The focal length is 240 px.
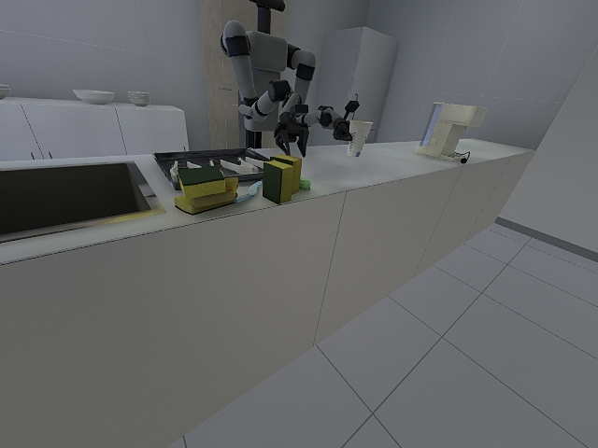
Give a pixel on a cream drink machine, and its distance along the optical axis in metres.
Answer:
[448,133], 1.304 metres

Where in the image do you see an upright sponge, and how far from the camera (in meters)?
(277,191), 0.587 meters

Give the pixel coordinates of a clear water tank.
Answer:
(428,133)

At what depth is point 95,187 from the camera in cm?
73.0

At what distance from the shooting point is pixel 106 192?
752mm

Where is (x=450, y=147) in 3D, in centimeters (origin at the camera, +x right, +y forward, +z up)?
(89.8, 139.4, 45.1)

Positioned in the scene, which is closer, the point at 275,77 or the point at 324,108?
the point at 324,108

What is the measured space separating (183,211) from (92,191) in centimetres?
44.7

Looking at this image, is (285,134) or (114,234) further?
(285,134)

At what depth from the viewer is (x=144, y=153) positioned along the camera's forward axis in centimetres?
206.5

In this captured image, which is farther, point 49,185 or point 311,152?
point 311,152

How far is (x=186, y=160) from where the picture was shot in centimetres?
83.8

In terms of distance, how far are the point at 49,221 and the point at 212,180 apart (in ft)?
1.988

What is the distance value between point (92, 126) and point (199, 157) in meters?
1.587

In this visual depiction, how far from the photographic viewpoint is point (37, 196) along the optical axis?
66.1 cm

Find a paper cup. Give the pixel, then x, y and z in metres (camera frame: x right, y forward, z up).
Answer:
(360, 130), at (0.229, 0.881, 0.351)

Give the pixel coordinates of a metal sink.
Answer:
[106,195]

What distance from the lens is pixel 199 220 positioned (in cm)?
49.4

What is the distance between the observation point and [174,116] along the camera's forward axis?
2075mm

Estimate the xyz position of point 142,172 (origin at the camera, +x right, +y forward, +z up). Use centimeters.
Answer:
(-46.6, 70.2, 15.4)

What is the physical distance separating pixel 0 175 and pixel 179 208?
51.3cm

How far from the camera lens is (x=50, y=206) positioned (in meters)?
0.687
